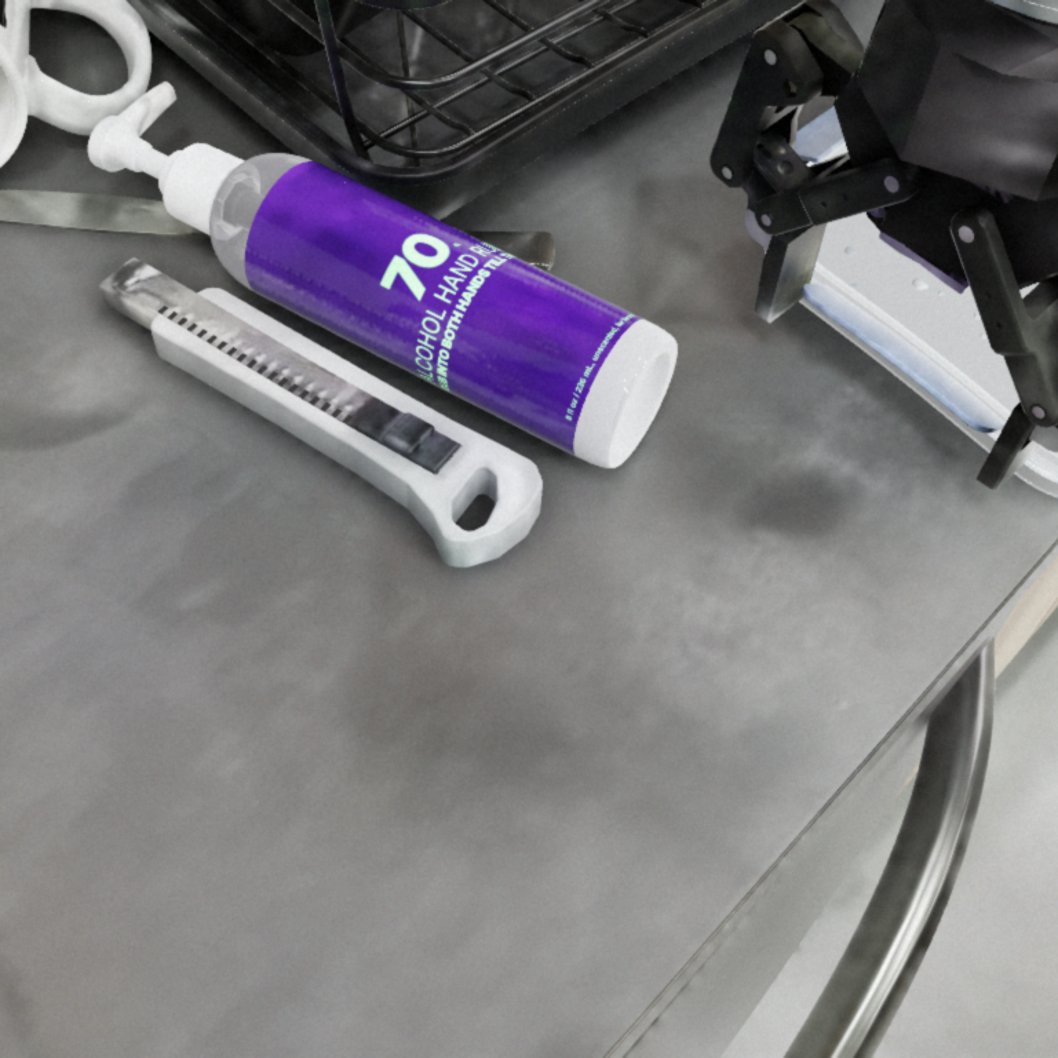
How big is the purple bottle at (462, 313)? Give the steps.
Real size ≈ 15.6 cm
Endpoints: (217, 191), (656, 411)
Size in the image = √((656 - 217)² + (411 - 191)²) = 491 px
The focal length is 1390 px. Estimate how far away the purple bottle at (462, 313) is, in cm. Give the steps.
Distance = focal length × real size / size in the image = 1390 × 15.6 / 491 = 44.2 cm
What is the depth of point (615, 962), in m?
0.358
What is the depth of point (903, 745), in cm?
48.8
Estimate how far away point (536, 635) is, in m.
0.410
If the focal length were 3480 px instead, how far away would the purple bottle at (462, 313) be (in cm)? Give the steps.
Distance = focal length × real size / size in the image = 3480 × 15.6 / 491 = 110.6 cm
